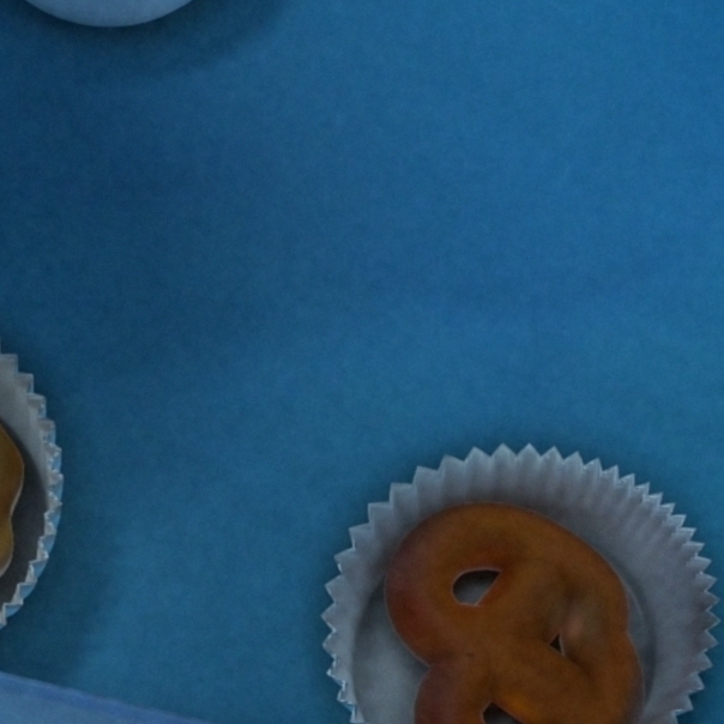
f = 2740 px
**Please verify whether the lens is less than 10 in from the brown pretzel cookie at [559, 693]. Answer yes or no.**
No

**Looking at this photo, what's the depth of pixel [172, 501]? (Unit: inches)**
17.0 in

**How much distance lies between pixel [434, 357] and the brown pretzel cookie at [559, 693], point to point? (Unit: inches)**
2.5 in

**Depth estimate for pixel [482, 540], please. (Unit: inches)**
16.5 in

